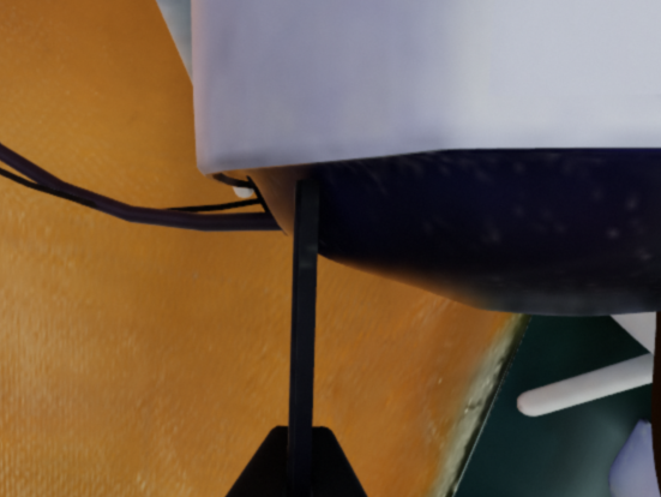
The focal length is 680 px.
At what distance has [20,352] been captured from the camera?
0.310 meters

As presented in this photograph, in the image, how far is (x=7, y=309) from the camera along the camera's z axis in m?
0.299

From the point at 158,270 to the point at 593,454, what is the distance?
289mm

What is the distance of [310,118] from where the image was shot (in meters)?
0.074

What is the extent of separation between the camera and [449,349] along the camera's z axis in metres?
0.355

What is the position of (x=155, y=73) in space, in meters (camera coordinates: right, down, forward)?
(-0.068, -0.068, 0.266)

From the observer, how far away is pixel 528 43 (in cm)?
6.1

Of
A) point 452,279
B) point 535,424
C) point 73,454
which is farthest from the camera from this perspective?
point 535,424

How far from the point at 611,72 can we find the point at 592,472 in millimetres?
422

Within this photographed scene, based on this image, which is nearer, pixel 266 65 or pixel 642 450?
pixel 266 65

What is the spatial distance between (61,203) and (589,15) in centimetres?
26.0

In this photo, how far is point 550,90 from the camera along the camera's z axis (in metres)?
0.061

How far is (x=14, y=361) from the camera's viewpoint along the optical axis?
0.312 meters

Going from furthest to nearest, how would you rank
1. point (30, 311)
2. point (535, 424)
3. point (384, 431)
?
point (535, 424)
point (384, 431)
point (30, 311)

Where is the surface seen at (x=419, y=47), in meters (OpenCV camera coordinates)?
(0.008, -0.019, 0.063)

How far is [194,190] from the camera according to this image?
0.952 ft

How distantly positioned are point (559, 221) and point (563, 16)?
0.87 inches

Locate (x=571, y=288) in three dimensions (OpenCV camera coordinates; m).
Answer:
(0.029, 0.005, 0.083)

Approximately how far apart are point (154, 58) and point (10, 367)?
0.159 m

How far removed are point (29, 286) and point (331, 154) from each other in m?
0.261

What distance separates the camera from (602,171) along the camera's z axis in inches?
2.72

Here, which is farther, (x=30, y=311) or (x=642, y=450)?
(x=642, y=450)
